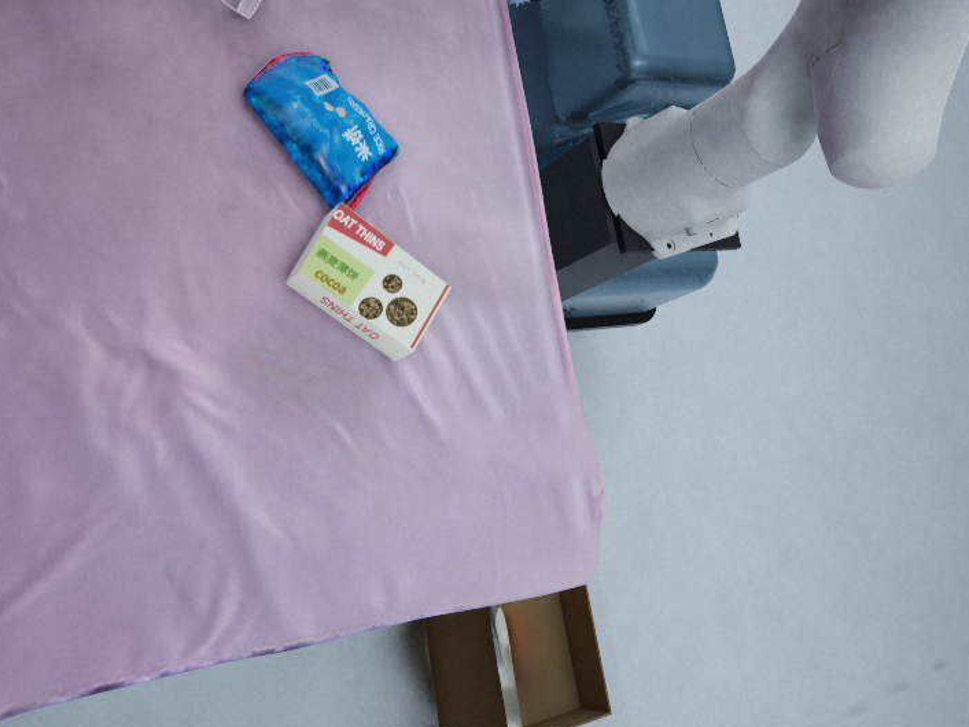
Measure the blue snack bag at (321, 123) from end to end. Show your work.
Actual span: about 16.5 cm
Edge pixels: (269, 60), (371, 185)
Span in the image = sqrt((371 - 269)^2 + (185 - 60)^2) = 161 px
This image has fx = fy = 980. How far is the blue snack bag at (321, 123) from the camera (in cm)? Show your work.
Distance from the camera = focal length * actual span / span in the image = 980 * 16.5 / 161 = 100.4 cm
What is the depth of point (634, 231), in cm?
122.8
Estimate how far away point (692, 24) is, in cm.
132.6
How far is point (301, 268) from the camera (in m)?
0.96
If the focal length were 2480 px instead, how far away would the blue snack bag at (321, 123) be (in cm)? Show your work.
Distance from the camera = focal length * actual span / span in the image = 2480 * 16.5 / 161 = 254.2 cm
